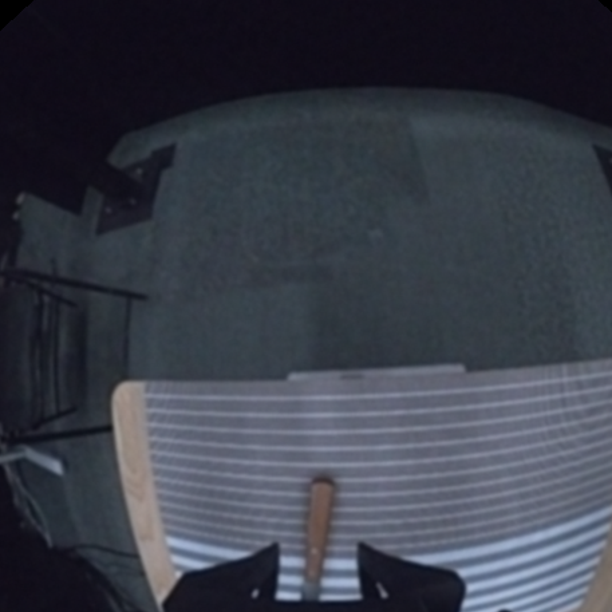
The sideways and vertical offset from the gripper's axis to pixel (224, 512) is 78 mm to the left and 24 mm down.
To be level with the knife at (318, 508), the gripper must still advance 66 mm.
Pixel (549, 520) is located 217 mm from the end effector's fingertips.
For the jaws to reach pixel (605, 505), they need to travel 284 mm to the right, 49 mm down and 43 mm forward.
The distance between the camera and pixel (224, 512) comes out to 218 mm.
